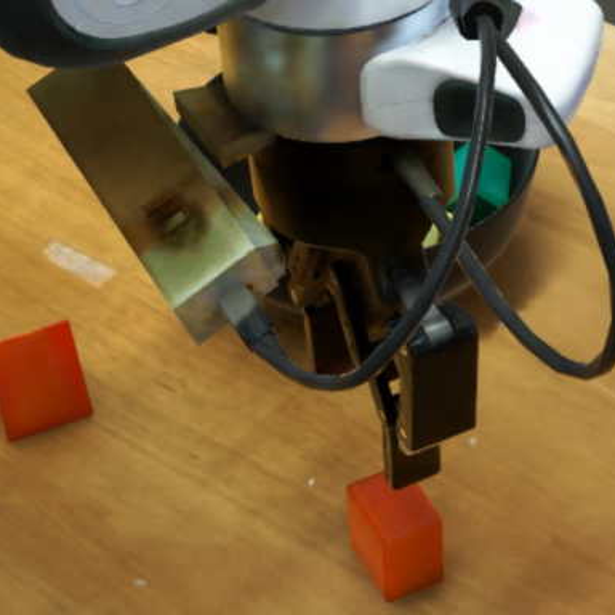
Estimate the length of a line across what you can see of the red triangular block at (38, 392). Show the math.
Real size ≈ 4.5 cm
Edges: (19, 334), (51, 429)
Size in the image = √((51 - 19)² + (429 - 334)²) = 100 px
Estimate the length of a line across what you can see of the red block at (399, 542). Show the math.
Real size ≈ 5.2 cm
Edges: (372, 474), (419, 590)
Size in the image = √((419 - 372)² + (590 - 474)²) = 125 px
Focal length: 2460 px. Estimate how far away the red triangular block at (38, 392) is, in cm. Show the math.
Depth = focal length × real size / size in the image = 2460 × 4.5 / 100 = 110.7 cm
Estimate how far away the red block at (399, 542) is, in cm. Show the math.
Depth = focal length × real size / size in the image = 2460 × 5.2 / 125 = 102.3 cm
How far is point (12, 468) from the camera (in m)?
1.084
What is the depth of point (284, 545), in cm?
104.1
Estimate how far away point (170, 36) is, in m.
0.758
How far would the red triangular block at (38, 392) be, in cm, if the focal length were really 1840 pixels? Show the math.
Depth = focal length × real size / size in the image = 1840 × 4.5 / 100 = 82.8 cm
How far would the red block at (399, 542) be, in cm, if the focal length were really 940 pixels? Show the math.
Depth = focal length × real size / size in the image = 940 × 5.2 / 125 = 39.1 cm
